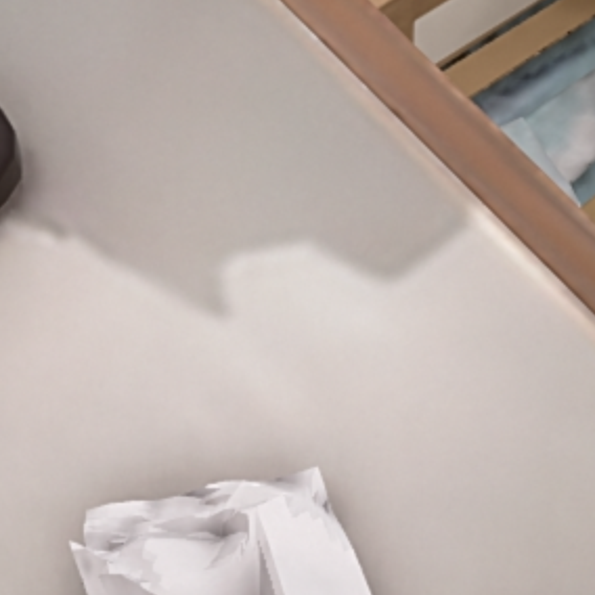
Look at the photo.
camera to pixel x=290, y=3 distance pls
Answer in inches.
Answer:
13 in
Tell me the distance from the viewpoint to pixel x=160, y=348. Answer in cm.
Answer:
30 cm
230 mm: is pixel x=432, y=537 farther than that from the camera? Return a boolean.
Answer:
True
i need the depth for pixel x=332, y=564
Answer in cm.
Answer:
26 cm
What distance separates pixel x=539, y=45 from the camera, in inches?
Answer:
44 in
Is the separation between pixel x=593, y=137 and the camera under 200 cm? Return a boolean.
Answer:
True
